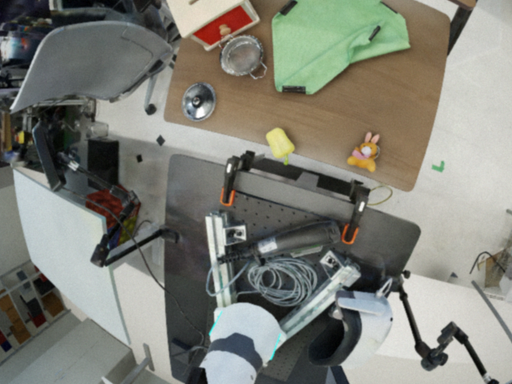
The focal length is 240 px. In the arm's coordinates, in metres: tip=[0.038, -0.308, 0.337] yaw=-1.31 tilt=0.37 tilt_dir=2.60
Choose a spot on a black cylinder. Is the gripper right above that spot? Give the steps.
Black cylinder: at (296, 244)
Going straight down, the gripper lands at: (314, 207)
Offset right in the picture ≈ -0.027 m
Offset up in the picture ≈ -0.059 m
Picture right, in the arm's axes = (cos(yaw), sin(yaw)) = (cos(-1.31), sin(-1.31)) = (0.258, -0.966)
Picture up, in the arm's axes = (-sin(yaw), cos(yaw)) = (0.966, 0.258)
Move = offset right * picture right + offset up * picture up = -0.027 * (0.258, -0.966) + (-0.059) * (0.966, 0.258) = (-0.064, 0.011) m
Goal = tip + move = (0.038, -0.308) + (-0.064, 0.011) = (-0.026, -0.297) m
Length of the move = sqrt((-0.064)^2 + 0.011^2) = 0.065 m
Lined up (within 0.02 m)? 0.065 >= 0.02, so no
